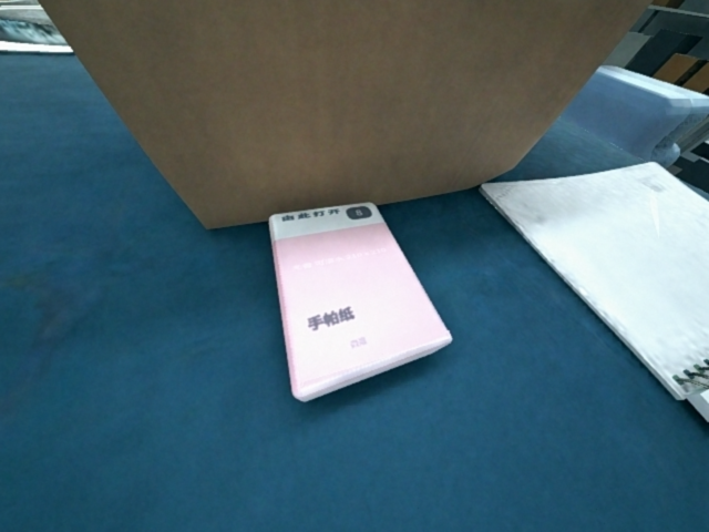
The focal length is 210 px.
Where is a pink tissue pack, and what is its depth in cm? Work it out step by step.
Position in the image: (370, 324)
Edge pixels: (280, 309), (423, 289)
Span in pixels = sqrt((423 - 280)^2 + (309 - 289)^2) = 144 px
Real span ≈ 5.2 cm
Depth = focal length * real span / span in pixels = 210 * 5.2 / 144 = 7.6 cm
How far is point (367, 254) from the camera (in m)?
0.086
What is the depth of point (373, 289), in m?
0.077
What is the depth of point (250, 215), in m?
0.112
